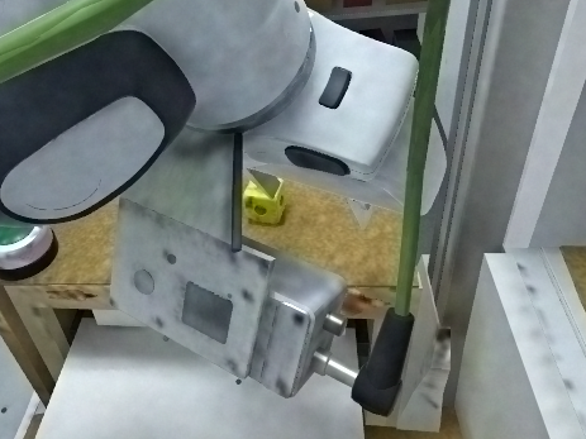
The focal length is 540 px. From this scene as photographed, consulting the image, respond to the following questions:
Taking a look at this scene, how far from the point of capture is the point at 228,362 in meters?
0.25

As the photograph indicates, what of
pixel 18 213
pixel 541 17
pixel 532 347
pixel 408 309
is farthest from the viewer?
pixel 532 347

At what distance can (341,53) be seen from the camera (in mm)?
267

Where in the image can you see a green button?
[12, 259]

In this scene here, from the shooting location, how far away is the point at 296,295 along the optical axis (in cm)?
24.0

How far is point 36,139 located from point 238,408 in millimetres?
401

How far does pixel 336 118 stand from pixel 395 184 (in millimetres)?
51

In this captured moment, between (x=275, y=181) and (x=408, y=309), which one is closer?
(x=408, y=309)

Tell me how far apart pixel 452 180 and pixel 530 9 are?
0.560 feet

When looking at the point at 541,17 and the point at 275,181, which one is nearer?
the point at 541,17

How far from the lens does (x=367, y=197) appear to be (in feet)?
1.12

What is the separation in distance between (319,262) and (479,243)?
0.433ft

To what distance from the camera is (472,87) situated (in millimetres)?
427

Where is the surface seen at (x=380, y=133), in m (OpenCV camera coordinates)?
(0.038, -0.041, 0.260)

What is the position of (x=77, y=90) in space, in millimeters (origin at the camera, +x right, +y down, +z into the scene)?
(-75, -45, 175)

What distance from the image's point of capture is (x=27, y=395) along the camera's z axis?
868mm

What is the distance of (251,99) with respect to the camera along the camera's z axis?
0.24 meters

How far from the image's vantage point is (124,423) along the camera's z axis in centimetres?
50.4
